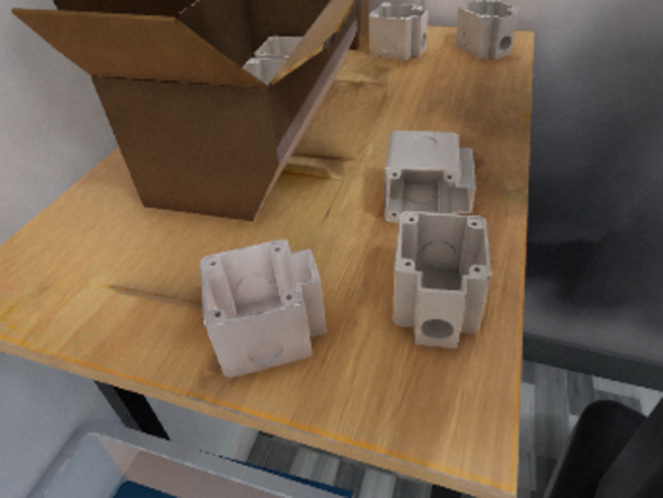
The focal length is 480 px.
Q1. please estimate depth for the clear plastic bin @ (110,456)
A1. 58.6 centimetres

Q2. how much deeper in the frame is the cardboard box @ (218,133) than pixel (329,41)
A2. 6.0 centimetres

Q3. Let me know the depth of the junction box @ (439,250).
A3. 34.1 centimetres

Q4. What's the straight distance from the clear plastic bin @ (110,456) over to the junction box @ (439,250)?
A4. 47.5 centimetres

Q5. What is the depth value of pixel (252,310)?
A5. 33.9 centimetres

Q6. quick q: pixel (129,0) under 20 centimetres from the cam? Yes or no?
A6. no

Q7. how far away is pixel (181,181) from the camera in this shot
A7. 39.7 centimetres

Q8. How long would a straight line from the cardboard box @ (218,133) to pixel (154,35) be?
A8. 9.0 centimetres

